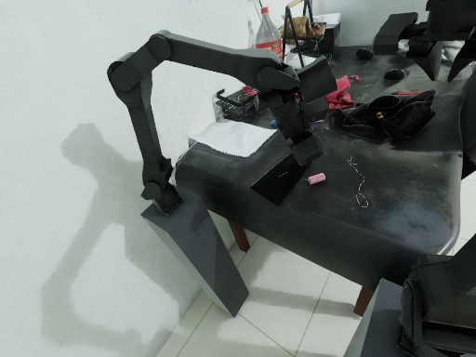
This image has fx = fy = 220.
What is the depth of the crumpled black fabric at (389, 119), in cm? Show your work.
True size ≈ 13.4 cm
Edges: (383, 95), (394, 137)
Size in the image = √((394 − 383)² + (137 − 95)²) = 43 px
Distance from the camera = focal length × true size / size in the image = 220 × 13.4 / 43 = 68.6 cm
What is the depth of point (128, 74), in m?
0.377
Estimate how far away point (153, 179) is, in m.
0.556
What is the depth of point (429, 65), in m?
0.331
